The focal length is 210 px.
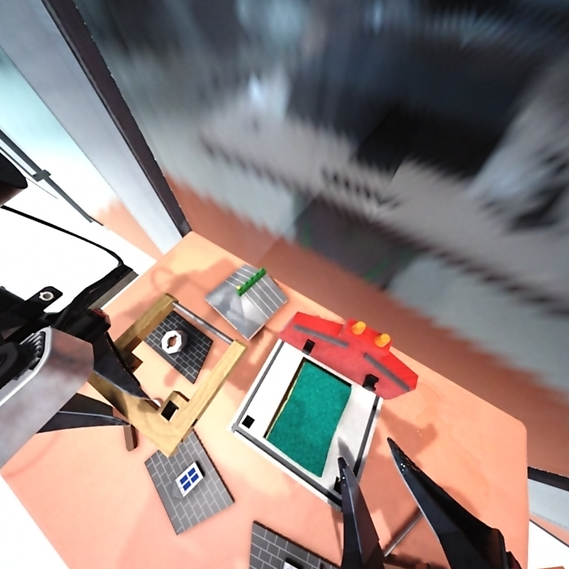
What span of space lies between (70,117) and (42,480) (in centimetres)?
60.4

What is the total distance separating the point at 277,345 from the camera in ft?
0.99

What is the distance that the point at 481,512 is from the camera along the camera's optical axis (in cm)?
27.9

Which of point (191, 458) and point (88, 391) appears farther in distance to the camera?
point (88, 391)

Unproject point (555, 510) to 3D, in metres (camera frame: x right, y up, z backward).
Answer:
(0.675, -0.563, -0.517)

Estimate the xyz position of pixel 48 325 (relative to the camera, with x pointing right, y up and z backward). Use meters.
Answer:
(-0.148, -0.025, -0.129)

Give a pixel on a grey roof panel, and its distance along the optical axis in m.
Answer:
(243, 304), 0.373 m

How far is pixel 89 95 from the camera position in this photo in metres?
0.31

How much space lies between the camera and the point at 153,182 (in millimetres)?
424

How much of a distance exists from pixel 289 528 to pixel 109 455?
267 millimetres

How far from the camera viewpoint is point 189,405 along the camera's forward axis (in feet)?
0.59

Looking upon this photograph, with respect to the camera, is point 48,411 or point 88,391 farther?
point 88,391

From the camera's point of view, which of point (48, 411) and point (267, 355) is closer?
point (48, 411)

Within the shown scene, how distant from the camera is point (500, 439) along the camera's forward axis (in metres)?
0.32

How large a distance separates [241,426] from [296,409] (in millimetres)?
71

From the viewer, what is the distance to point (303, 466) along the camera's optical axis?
0.737 ft

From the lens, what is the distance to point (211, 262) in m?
0.46

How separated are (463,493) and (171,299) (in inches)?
18.40

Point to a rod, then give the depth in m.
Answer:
[396,539], 0.260 m
